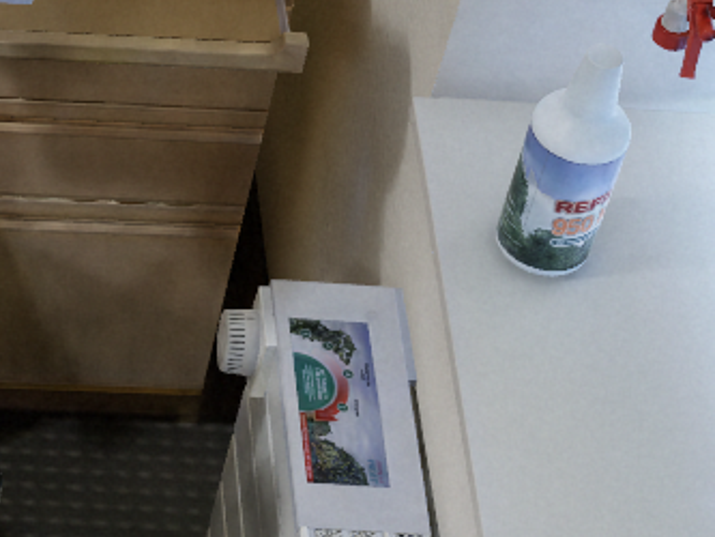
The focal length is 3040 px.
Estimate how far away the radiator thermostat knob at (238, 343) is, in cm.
285.0
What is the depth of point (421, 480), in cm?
274.6
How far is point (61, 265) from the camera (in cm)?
332.3
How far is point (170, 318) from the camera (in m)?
3.397
